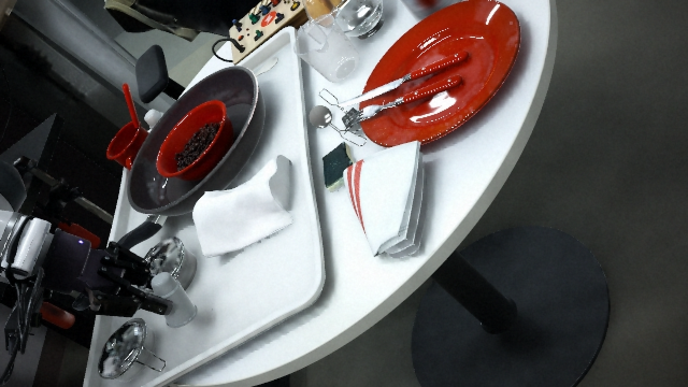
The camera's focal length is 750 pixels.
> How distant is the red bowl at pixel 173,140 from the grey container at pixel 181,302? Round it.
around 43 cm
> how far away is the grey container at pixel 181,302 from the camera in this shot
Round it.
around 101 cm
> The red bowl at pixel 173,140 — depth? Round it.
around 136 cm
> what is distance of the knobbed steel lid at pixel 126,343 to the camera
Round it.
around 109 cm
> the clear plastic measuring cup at pixel 327,39, width
Round it.
around 7 cm
> What is the maximum extent of the knobbed steel lid at pixel 126,343? Round it.
around 9 cm
> Tell me the distance from the viewpoint to the clear plastic measuring cup at pixel 327,39. Round it.
around 115 cm
